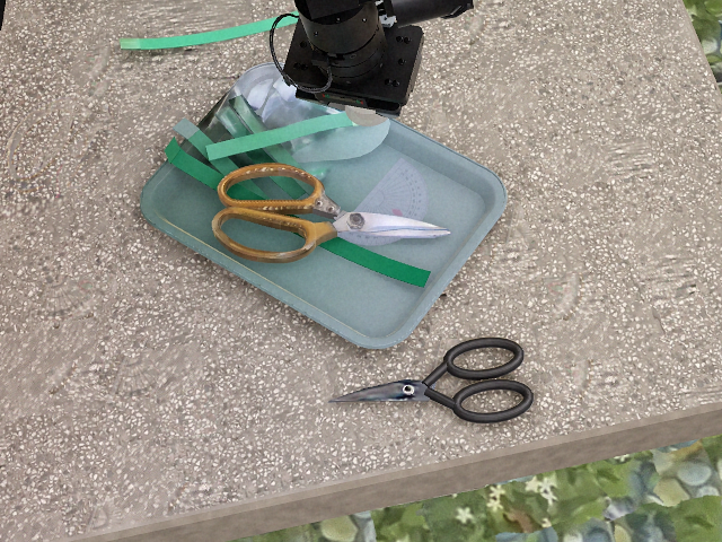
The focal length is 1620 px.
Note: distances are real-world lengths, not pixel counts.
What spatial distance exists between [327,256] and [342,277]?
2.5cm

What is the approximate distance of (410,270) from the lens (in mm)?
1388

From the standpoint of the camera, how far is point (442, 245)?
4.627 ft

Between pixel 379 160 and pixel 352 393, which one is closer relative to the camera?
pixel 352 393

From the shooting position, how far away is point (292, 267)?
1.403 metres

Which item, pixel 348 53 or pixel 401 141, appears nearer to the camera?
pixel 348 53

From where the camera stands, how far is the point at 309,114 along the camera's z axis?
4.828ft

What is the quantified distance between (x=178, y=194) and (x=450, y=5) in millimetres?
370

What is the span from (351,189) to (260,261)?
0.363 ft

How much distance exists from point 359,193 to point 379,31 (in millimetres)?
240

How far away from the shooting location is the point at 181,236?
1.404m

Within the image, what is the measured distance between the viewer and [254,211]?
1409 mm

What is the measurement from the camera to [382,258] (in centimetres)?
140.0

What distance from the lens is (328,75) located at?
1242 mm

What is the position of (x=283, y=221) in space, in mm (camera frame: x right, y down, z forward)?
(-67, -43, 1405)

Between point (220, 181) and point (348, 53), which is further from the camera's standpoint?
point (220, 181)

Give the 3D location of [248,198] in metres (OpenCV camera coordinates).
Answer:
(-0.099, -0.064, 1.432)
